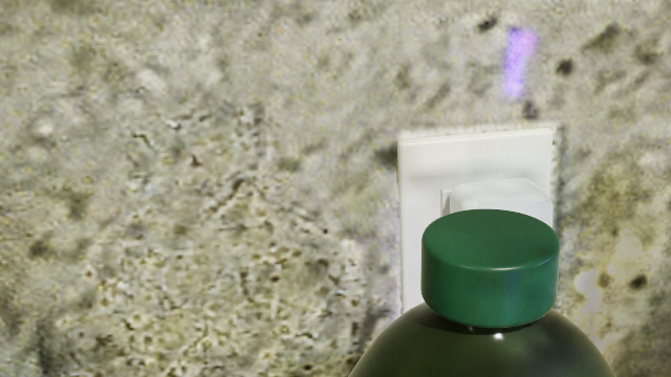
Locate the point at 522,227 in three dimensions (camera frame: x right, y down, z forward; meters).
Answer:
(0.058, 0.012, 0.372)

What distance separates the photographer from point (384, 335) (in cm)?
39.0

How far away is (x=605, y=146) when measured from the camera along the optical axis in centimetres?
52.7

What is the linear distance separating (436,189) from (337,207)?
4.4 centimetres

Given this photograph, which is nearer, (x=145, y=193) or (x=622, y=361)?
(x=145, y=193)

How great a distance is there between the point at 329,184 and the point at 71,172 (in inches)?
4.26

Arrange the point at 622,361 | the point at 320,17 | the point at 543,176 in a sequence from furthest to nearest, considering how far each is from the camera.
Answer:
the point at 622,361 > the point at 543,176 > the point at 320,17

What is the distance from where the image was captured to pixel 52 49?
0.478 metres

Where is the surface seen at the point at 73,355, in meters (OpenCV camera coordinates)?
(-0.116, 0.074, 0.535)

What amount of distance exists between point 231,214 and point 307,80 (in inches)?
2.67

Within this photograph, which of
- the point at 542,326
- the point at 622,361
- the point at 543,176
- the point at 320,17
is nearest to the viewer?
the point at 542,326

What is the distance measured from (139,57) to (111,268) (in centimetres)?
9.6

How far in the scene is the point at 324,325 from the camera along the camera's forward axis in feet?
1.789

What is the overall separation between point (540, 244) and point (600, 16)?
174 mm

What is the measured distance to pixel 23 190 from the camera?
0.500 metres

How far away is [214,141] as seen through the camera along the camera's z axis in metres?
0.503

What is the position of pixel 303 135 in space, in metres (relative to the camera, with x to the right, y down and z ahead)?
(-0.013, -0.022, 0.507)

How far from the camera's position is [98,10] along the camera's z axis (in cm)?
47.4

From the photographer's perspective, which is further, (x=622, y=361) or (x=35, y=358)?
(x=622, y=361)

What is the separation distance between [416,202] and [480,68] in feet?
0.209

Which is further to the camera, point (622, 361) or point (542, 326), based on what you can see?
point (622, 361)

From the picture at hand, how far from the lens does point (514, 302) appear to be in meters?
0.354

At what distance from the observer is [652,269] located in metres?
0.556
